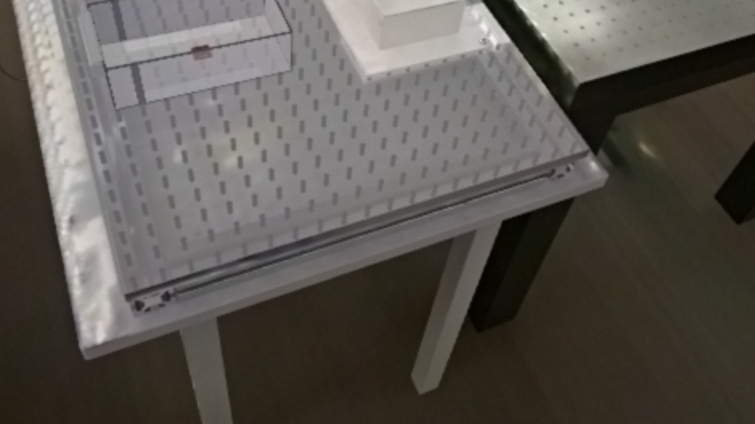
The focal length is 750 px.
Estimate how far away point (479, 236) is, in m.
1.00
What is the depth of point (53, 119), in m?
0.84
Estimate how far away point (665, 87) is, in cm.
102.5
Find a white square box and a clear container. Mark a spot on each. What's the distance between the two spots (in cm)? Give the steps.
White square box: at (383, 5), depth ≈ 94.4 cm
Clear container: at (246, 34), depth ≈ 88.3 cm
Difference across the image ≈ 16.2 cm
Depth difference = 94.4 - 88.3 = 6.1 cm
Distance = sqrt(difference across the image^2 + depth difference^2) = sqrt(16.2^2 + 6.1^2) = 17.3 cm
